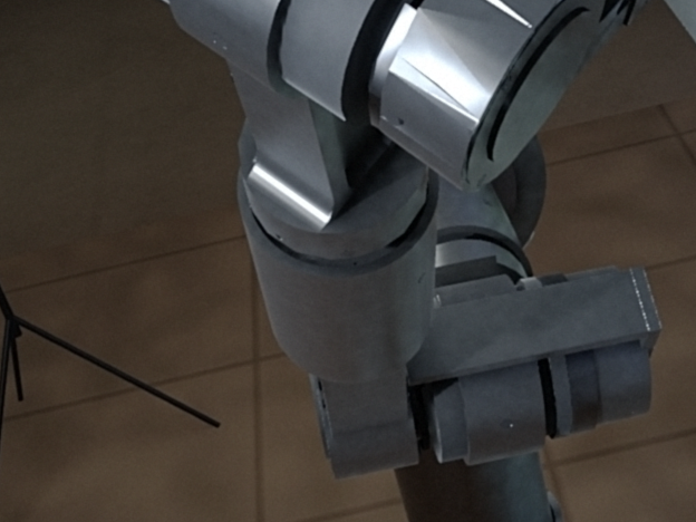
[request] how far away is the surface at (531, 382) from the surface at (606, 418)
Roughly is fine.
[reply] About 2 inches
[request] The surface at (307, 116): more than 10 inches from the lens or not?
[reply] Yes
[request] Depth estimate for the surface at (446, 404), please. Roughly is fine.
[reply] About 27 inches
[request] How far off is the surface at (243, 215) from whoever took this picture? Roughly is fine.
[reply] About 19 inches
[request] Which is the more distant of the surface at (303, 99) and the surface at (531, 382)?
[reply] The surface at (531, 382)
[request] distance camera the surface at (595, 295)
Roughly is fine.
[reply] About 26 inches
